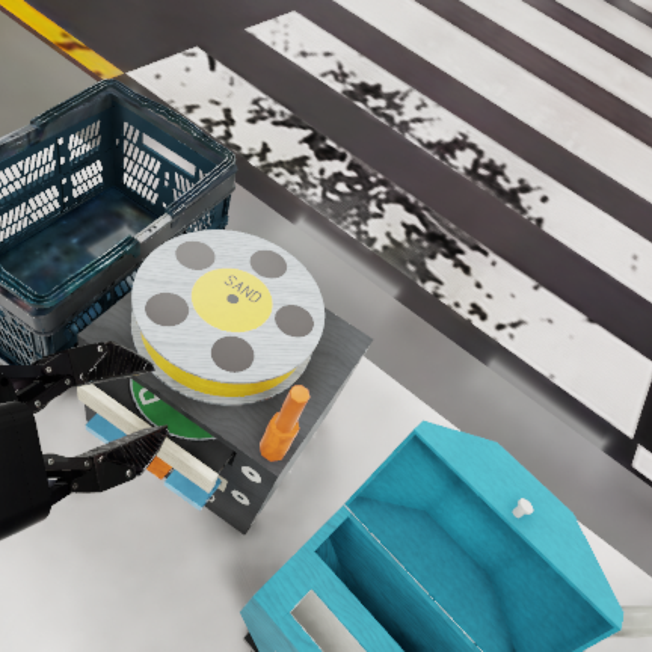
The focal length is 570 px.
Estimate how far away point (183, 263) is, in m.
0.511
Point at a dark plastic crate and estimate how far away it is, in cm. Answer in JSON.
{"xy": [39, 264], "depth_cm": 70.3}
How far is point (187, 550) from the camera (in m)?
0.562
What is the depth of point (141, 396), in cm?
49.5
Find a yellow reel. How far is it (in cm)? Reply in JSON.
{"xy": [270, 320], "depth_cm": 50.0}
